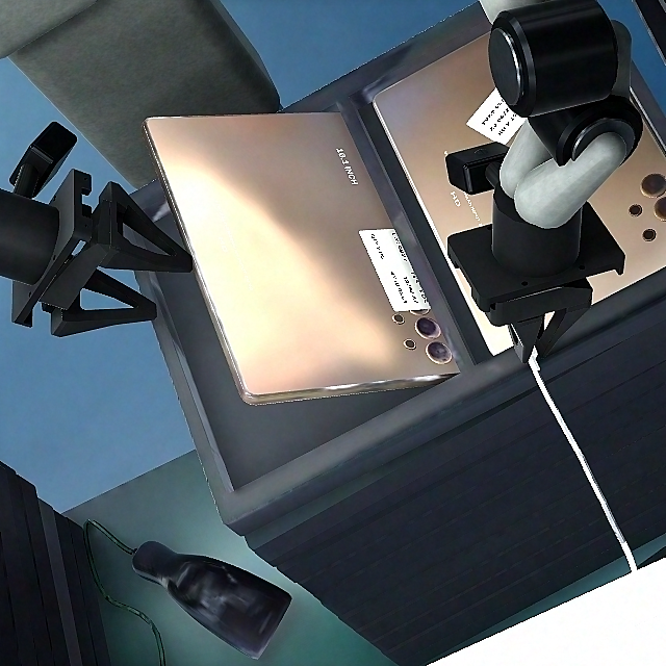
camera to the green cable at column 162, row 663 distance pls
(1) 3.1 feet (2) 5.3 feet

2

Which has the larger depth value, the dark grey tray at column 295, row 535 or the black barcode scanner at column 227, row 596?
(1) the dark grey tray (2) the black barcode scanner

2

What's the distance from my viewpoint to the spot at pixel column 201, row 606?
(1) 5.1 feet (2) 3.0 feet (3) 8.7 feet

1

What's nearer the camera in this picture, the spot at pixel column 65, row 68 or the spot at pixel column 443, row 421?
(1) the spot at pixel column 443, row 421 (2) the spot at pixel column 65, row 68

1

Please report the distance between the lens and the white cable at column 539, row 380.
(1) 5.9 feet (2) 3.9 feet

2

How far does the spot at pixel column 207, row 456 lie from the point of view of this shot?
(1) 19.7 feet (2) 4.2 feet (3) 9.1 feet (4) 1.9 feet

2

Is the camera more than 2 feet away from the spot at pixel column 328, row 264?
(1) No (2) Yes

2

